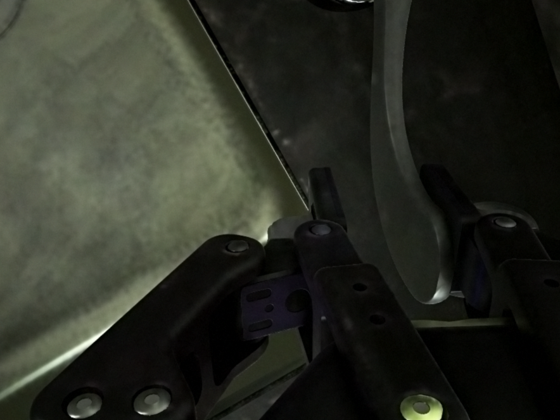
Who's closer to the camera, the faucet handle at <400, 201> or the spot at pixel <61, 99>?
The faucet handle at <400, 201>.
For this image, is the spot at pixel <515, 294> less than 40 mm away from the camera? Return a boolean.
False
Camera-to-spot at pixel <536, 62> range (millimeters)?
About 245 mm.
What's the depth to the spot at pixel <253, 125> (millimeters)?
About 359 mm.
